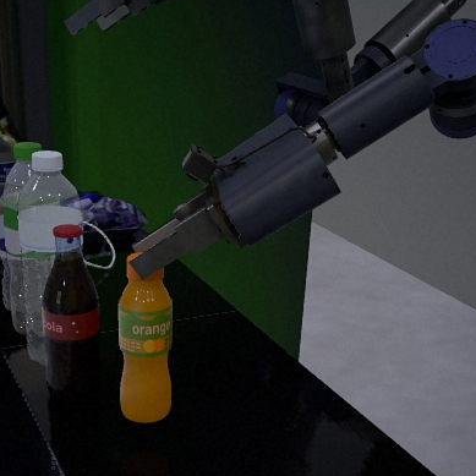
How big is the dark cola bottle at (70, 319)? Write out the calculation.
Actual size: about 17.2 cm
Edges: (69, 238), (72, 402)
Apparent size = sqrt((72 - 69)^2 + (402 - 238)^2) = 164 px
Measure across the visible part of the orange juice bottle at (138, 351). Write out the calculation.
Actual size: about 4.1 cm
Edges: (122, 351), (168, 351)
Apparent size = 168 - 122 = 46 px
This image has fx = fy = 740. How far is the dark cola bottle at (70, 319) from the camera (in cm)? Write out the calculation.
Distance from the camera = focal length * actual size / apparent size = 740 * 17.2 / 164 = 77.6 cm
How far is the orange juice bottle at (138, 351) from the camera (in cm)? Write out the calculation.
Distance from the camera = focal length * actual size / apparent size = 740 * 4.1 / 46 = 66.0 cm
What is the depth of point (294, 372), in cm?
86.1
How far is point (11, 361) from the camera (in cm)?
84.6
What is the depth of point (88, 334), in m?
0.743
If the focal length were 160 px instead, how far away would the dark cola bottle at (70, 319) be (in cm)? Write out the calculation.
Distance from the camera = focal length * actual size / apparent size = 160 * 17.2 / 164 = 16.8 cm
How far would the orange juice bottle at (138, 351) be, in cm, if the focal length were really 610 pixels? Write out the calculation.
Distance from the camera = focal length * actual size / apparent size = 610 * 4.1 / 46 = 54.4 cm
